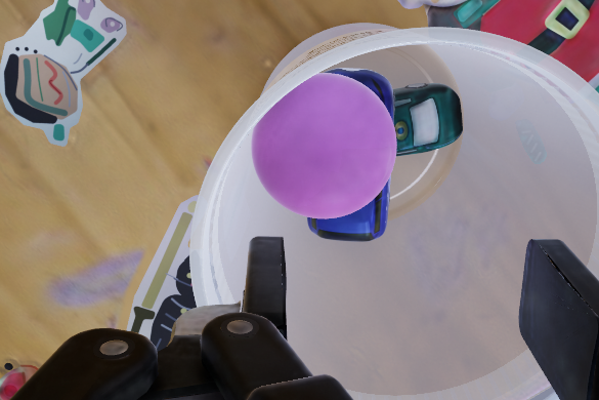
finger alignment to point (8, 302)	Left by 146mm and down by 91mm
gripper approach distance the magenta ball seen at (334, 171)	80mm
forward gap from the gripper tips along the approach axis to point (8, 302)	166mm
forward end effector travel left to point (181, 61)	167mm
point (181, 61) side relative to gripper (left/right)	Left
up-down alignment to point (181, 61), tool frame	Up by 17mm
